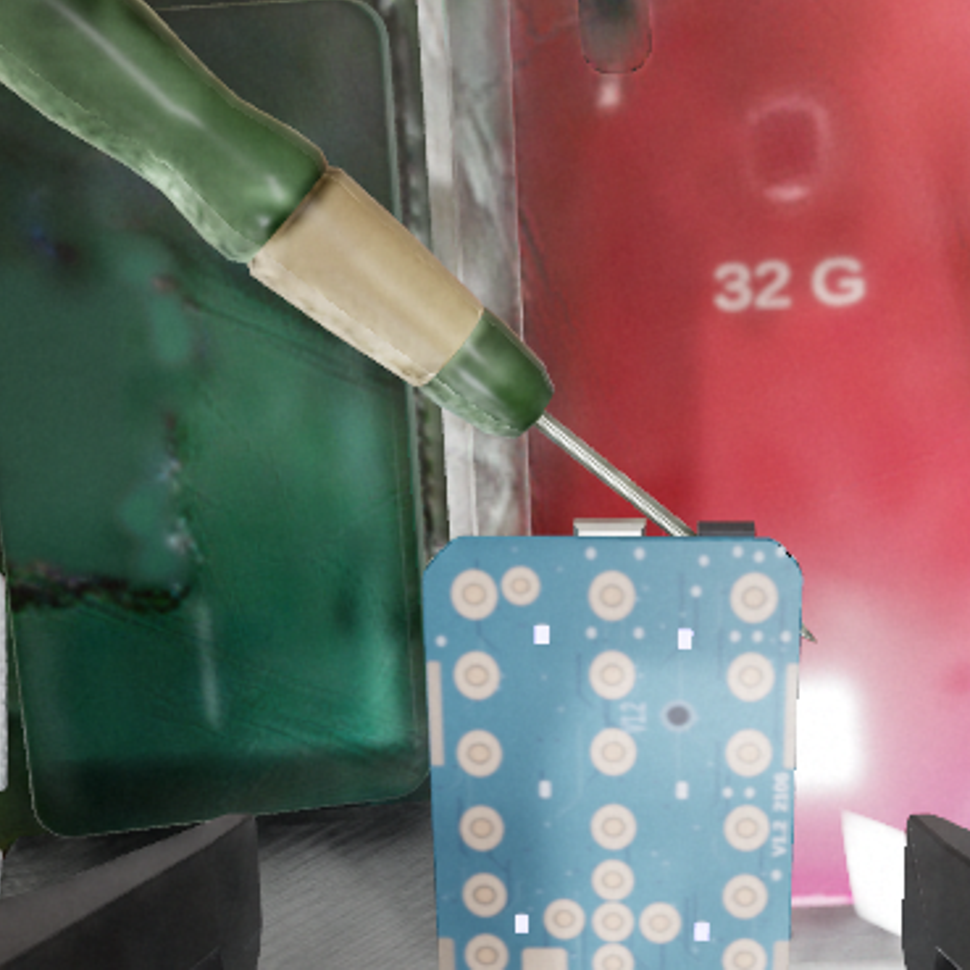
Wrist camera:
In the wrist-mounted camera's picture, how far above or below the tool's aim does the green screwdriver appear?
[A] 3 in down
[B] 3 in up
[B] 3 in up

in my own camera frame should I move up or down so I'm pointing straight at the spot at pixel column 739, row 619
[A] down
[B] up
[B] up

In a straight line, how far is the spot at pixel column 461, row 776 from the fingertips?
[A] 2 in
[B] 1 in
[B] 1 in

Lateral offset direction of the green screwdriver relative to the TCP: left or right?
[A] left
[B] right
[A] left

